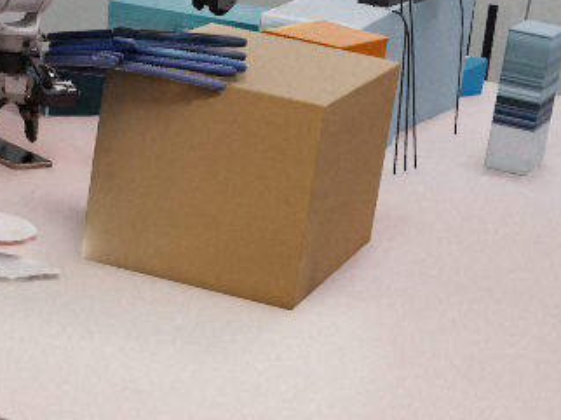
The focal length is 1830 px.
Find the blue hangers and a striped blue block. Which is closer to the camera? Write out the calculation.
Blue hangers: at (74, 65), depth ≈ 242.4 cm
Striped blue block: at (532, 65), depth ≈ 326.3 cm
Depths: 242.4 < 326.3
Answer: blue hangers
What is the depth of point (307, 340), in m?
2.238
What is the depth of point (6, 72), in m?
2.842
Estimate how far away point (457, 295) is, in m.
2.520
